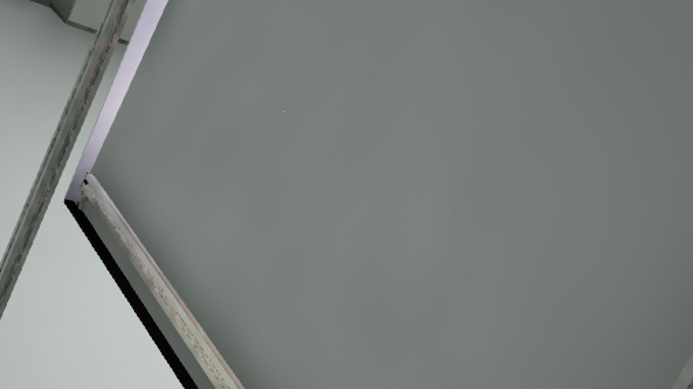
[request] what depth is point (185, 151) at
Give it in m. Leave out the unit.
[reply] 1.52
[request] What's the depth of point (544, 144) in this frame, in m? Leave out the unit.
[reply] 0.95
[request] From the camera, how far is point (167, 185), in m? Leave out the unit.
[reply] 1.54
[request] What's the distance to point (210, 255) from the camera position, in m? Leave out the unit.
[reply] 1.39
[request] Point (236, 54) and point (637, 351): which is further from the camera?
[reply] point (236, 54)
